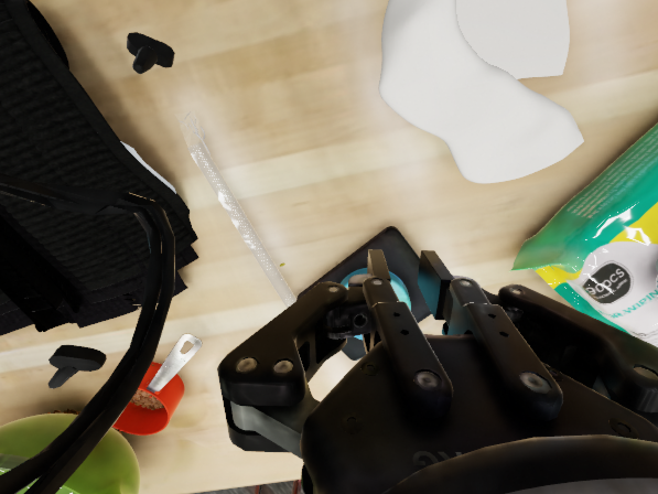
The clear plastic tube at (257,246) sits 26.7 centimeters from the camera.
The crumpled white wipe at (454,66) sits 18.1 centimeters from the camera.
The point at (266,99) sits 23.1 centimeters from the camera.
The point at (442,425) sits 6.5 centimeters from the camera.
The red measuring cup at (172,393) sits 33.0 centimeters from the camera.
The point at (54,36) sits 21.7 centimeters from the camera.
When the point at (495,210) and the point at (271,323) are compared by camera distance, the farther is the point at (495,210).
